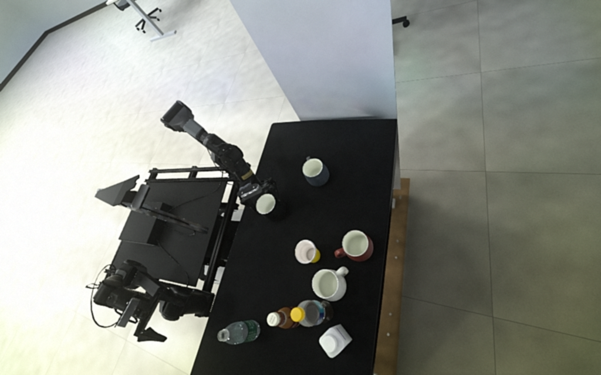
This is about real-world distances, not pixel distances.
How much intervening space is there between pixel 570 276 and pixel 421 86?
1.446 m

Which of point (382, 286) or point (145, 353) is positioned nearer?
point (382, 286)

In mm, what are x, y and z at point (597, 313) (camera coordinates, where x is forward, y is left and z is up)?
(1054, -1304, -553)

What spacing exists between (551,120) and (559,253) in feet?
2.601

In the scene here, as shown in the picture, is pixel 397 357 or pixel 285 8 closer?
pixel 285 8

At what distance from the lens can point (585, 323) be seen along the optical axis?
1.054m

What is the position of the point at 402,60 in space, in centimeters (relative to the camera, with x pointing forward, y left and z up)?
(203.2, -86.3, 108.2)

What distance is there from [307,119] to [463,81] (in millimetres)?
1379

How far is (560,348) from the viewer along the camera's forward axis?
1051 mm

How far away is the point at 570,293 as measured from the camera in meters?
1.107

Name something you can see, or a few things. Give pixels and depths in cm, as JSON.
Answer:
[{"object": "cola bottle", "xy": [320, 311], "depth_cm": 63.6}, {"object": "white mug", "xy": [333, 288], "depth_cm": 78.7}, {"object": "white container", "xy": [334, 344], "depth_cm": 61.6}, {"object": "water bottle", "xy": [236, 329], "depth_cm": 72.4}, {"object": "red mug", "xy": [355, 246], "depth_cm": 81.4}, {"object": "gray mug", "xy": [310, 169], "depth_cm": 98.3}]

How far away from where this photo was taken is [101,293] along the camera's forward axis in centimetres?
71.8

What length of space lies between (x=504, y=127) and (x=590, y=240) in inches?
28.94

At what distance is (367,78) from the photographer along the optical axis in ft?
2.699

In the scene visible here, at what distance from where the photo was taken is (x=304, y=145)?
1.082 meters

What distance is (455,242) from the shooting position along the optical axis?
1357mm

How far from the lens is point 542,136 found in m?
1.411
